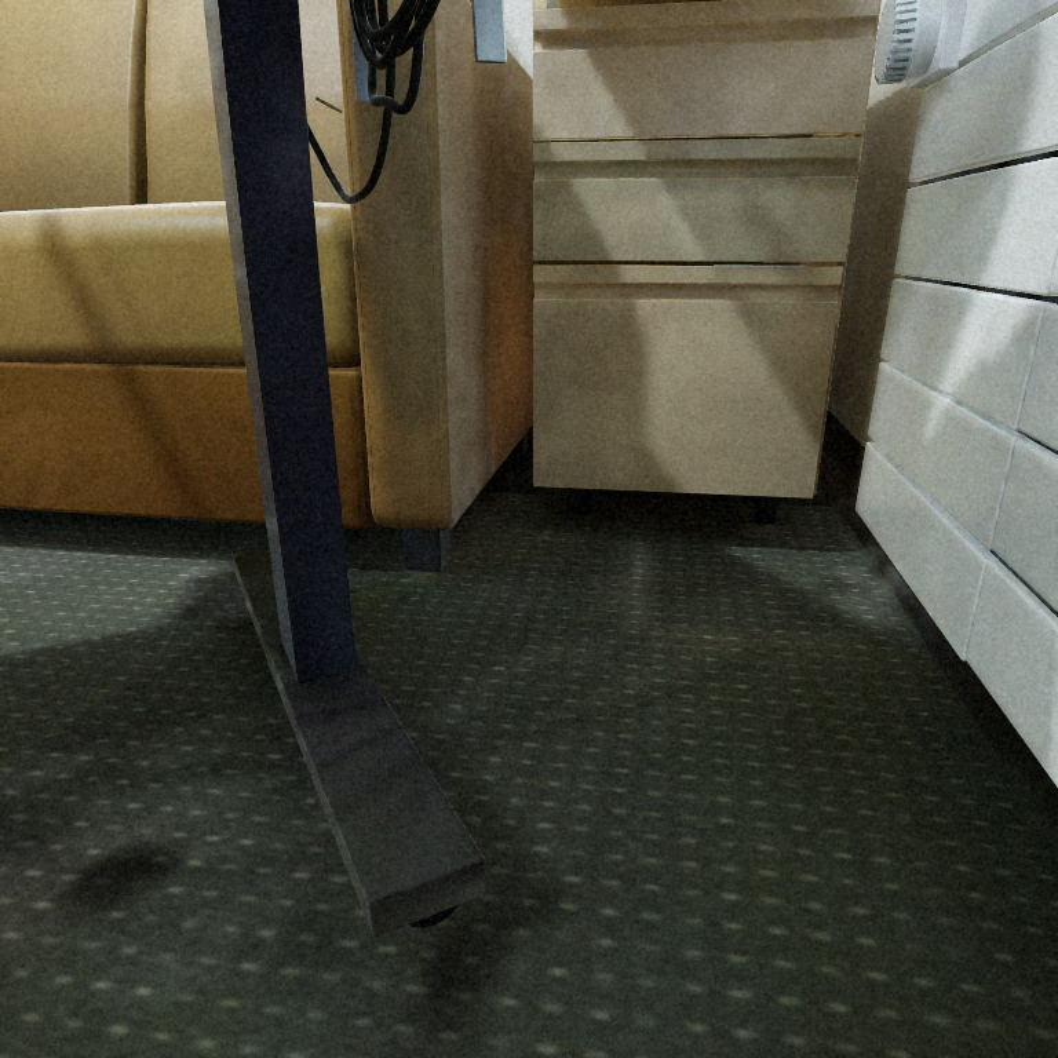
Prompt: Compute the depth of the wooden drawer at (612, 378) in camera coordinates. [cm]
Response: About 105.6 centimeters

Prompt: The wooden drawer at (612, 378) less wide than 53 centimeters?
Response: Yes

